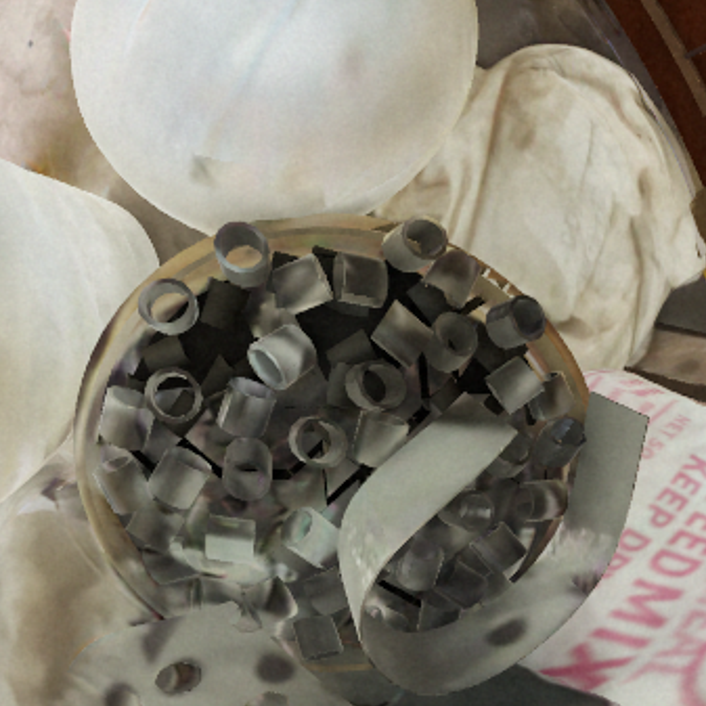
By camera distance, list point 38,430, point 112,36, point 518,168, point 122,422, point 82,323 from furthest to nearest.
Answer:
point 518,168 > point 82,323 > point 38,430 > point 122,422 > point 112,36

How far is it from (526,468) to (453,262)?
14.2cm

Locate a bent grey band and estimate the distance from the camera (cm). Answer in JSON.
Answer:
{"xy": [403, 497], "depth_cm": 18.9}

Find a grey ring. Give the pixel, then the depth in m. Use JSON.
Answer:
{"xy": [292, 346], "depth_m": 0.222}

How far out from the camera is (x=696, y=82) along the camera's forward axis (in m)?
0.497

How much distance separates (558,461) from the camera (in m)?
0.262

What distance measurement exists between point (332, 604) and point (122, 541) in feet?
0.409

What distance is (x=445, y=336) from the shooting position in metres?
0.264

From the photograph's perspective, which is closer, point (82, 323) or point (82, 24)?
point (82, 24)

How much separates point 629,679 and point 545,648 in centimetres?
8.2

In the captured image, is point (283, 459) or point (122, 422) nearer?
point (122, 422)

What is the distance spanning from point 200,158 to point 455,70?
14.1 cm

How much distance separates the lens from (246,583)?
26.0cm

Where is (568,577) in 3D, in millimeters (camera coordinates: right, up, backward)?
(123, -143, -241)

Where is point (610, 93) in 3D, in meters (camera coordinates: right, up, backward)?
(0.420, 0.398, -0.579)

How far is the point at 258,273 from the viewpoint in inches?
8.21

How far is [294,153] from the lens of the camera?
194mm

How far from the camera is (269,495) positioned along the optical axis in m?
0.255

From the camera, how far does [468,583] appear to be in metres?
0.255
